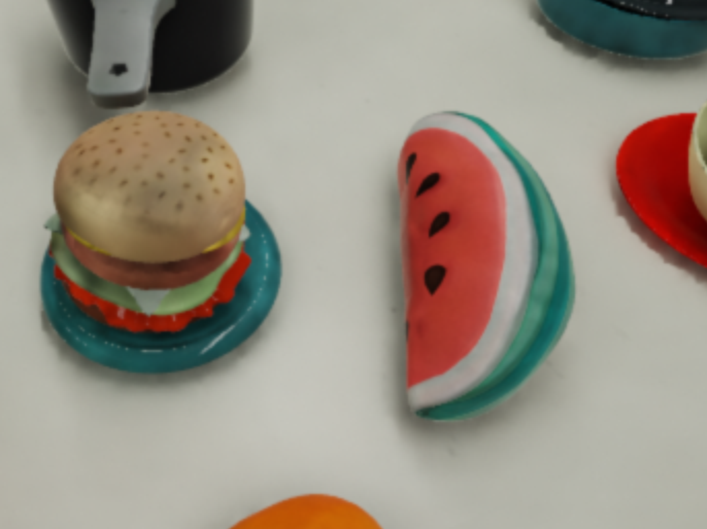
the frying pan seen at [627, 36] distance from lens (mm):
374
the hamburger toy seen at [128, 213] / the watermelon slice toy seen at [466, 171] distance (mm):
130
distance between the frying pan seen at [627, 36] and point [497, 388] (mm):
245
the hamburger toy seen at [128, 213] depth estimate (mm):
192
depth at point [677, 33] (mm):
370
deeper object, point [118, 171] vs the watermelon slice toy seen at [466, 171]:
watermelon slice toy seen at [466, 171]
